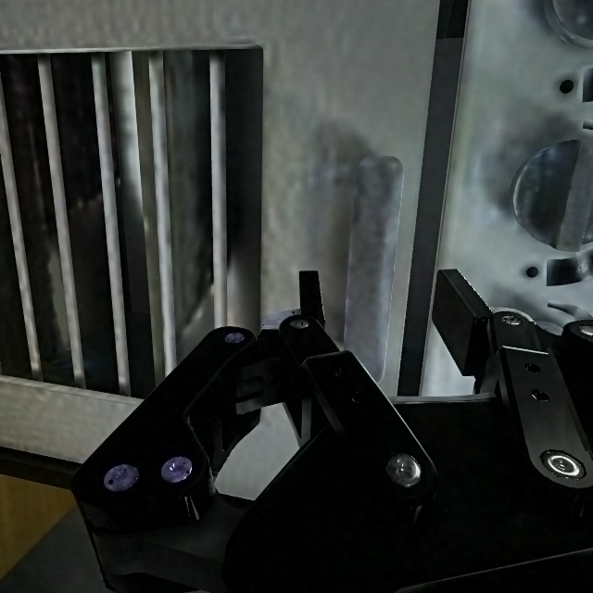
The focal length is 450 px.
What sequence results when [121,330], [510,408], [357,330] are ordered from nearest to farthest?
1. [510,408]
2. [357,330]
3. [121,330]

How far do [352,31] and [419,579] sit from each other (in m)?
0.191

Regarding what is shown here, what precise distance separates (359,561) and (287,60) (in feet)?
0.622

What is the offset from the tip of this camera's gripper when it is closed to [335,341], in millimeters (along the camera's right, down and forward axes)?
(-10, 23, 52)

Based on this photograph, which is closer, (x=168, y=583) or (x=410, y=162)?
(x=168, y=583)

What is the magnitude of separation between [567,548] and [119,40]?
0.243 metres

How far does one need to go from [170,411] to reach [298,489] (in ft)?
0.104

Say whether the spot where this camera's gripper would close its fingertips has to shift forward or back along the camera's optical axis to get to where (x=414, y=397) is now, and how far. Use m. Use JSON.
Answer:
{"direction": "back", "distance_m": 0.071}

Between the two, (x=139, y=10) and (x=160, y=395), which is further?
(x=139, y=10)

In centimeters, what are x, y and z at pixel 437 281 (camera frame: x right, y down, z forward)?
(5.1, -0.6, 16.6)

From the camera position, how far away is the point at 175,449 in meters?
0.083

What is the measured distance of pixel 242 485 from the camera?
26.2 cm

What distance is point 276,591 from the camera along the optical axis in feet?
0.204

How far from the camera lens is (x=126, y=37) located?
0.683 feet

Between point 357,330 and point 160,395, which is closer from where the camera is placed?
point 160,395

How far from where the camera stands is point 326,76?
19.2 cm

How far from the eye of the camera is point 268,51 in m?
0.195

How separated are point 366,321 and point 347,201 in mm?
56

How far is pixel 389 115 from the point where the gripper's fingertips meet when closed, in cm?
7.7

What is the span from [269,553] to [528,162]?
0.162 metres

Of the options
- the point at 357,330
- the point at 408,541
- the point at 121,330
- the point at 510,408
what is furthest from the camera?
the point at 121,330

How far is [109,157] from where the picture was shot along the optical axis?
23.5 cm

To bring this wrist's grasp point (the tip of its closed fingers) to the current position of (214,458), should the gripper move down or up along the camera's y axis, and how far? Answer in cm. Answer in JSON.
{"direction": "down", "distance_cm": 3.9}

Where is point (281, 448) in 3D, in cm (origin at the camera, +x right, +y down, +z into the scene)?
(-0.8, 8.3, 24.8)

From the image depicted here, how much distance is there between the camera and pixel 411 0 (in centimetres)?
17.7

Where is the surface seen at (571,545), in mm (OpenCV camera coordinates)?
(41, 37, 68)

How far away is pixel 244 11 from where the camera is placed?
19.3 cm
